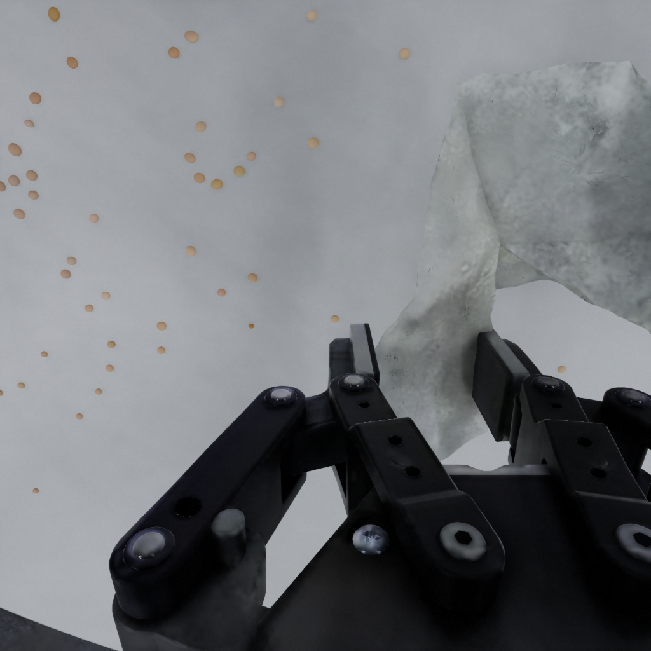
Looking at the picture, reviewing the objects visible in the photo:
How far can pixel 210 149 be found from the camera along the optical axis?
19.7 cm

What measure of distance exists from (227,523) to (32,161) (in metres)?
0.187

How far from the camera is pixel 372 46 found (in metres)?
0.183

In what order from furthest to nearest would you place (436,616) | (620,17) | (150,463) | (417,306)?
(150,463), (620,17), (417,306), (436,616)

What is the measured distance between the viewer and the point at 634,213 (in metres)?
0.132

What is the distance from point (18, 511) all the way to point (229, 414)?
0.471ft

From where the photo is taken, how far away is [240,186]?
20.4cm

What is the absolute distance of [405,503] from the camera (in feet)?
0.246

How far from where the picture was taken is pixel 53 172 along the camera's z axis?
0.658 feet

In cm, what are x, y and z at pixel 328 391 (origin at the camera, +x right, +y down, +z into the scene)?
(0.1, 1.8, 12.8)

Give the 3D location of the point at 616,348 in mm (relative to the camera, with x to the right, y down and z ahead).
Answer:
(143, 11, 238)

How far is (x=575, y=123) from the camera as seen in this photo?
129 millimetres

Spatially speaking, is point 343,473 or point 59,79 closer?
point 343,473

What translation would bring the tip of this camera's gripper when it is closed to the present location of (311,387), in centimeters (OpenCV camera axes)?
(-3.8, 2.4, 7.7)

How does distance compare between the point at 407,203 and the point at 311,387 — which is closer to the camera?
the point at 407,203

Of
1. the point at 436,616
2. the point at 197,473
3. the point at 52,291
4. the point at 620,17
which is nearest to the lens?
the point at 436,616

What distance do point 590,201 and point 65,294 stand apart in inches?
8.44

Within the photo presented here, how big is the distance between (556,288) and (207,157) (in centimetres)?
16.6

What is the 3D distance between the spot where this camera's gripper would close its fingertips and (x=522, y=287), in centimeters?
8.6

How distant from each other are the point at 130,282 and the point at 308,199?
3.54 inches

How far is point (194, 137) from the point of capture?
0.195 m

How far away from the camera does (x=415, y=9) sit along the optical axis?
0.178 m

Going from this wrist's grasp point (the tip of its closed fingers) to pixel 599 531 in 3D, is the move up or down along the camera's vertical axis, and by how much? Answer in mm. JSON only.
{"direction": "down", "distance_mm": 22}

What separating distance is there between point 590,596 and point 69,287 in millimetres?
225

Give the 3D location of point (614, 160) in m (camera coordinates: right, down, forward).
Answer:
(0.076, -0.043, 0.127)

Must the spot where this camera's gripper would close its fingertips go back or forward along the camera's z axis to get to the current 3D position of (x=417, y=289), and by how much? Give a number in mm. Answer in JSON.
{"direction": "back", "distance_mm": 27}
